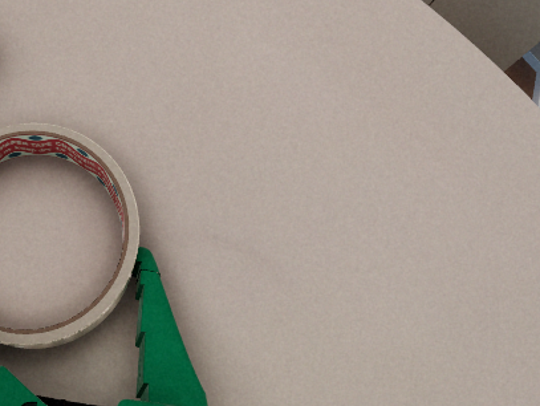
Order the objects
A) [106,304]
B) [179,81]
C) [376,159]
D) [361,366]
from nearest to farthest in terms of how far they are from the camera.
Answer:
[106,304]
[361,366]
[179,81]
[376,159]

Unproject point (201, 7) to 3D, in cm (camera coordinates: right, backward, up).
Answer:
(-4.3, -24.7, 12.0)

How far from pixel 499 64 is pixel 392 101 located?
5.797ft

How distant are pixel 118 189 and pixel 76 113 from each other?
5.6 centimetres

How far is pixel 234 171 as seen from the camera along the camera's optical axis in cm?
21.2

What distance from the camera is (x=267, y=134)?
0.227m

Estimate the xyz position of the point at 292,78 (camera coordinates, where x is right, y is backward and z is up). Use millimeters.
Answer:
(13, -250, 73)

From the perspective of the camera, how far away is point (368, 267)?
0.219m

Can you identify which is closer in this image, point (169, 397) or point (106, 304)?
point (169, 397)

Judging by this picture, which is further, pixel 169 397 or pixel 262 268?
pixel 262 268

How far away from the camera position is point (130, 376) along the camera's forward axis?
0.159m

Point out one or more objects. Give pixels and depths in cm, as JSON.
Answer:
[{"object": "masking tape roll", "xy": [69, 329], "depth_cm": 14.0}]

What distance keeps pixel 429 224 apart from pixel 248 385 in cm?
14.2

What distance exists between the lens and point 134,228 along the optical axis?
6.45 inches

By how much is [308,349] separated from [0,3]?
0.250m

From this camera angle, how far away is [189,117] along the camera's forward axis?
0.702 feet

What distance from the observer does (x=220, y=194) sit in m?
0.204

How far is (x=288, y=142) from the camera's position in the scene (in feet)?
0.756
